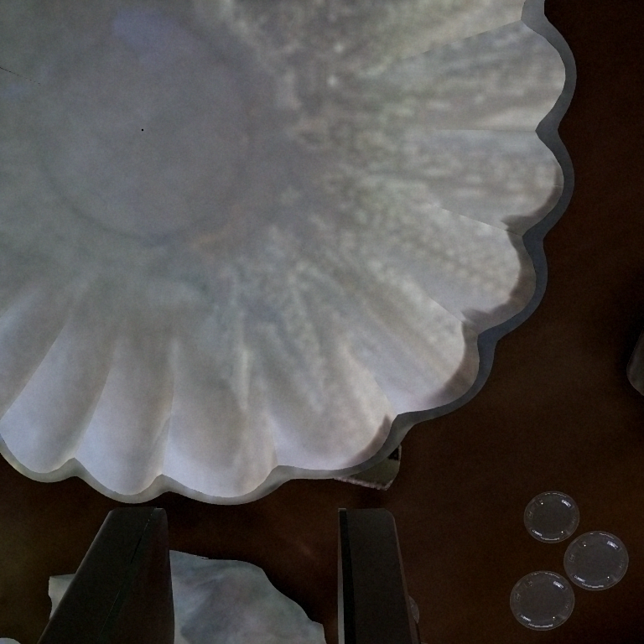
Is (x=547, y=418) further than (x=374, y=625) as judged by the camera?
Yes

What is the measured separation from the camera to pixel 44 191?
0.614 feet

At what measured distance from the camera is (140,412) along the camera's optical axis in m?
0.163

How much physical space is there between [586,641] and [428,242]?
0.501ft

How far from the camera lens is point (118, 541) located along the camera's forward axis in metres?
0.089

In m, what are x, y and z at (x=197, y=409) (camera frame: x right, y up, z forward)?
(-0.027, -0.019, 0.162)

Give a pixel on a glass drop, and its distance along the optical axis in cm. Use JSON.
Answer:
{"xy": [551, 508], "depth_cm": 21.3}

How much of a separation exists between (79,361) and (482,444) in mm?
112

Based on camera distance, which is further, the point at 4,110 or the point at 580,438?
the point at 580,438

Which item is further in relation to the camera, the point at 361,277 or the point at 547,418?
the point at 547,418

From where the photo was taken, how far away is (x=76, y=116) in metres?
0.183

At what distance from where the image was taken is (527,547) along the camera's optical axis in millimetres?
225

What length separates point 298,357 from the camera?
0.166m

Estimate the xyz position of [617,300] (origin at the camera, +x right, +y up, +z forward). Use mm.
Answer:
(80, 6, 204)

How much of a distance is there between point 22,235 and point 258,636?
4.94 inches

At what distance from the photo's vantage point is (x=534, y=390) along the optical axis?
0.690ft

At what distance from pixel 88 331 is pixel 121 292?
14 mm

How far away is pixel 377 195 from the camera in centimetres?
16.6
